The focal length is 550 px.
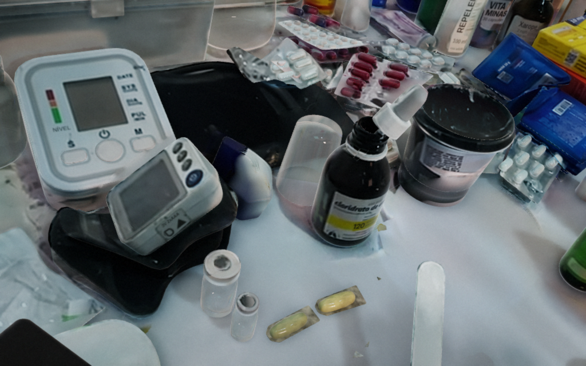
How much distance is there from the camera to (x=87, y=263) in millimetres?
362

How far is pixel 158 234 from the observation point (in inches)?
13.61

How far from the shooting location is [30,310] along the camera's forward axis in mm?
344

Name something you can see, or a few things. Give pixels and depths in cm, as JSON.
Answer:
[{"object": "small glass vial", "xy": [224, 295], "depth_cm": 35.1}, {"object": "dark dropper bottle", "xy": [357, 211], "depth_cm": 39.8}, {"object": "white spatula", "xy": [427, 278], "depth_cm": 32.4}, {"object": "yellow blister strip", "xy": [296, 325], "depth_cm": 36.7}]

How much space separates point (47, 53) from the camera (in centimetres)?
49.6

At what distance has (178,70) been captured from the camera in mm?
529

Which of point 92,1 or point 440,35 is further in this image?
point 440,35

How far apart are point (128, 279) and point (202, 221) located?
0.198 ft

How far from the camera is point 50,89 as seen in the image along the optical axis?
0.424 metres

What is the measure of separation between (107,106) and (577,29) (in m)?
0.521

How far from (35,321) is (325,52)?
390mm

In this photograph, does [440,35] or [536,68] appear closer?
[536,68]

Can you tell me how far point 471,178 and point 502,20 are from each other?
1.076 feet

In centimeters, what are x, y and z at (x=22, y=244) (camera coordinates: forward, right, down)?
(37.8, -18.5, 4.2)

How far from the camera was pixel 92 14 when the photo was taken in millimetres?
480

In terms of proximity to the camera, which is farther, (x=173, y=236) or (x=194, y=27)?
(x=194, y=27)

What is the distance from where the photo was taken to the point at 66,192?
39.0 cm

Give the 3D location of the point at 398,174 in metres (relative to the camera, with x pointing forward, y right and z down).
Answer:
(0.502, 0.095, -0.008)
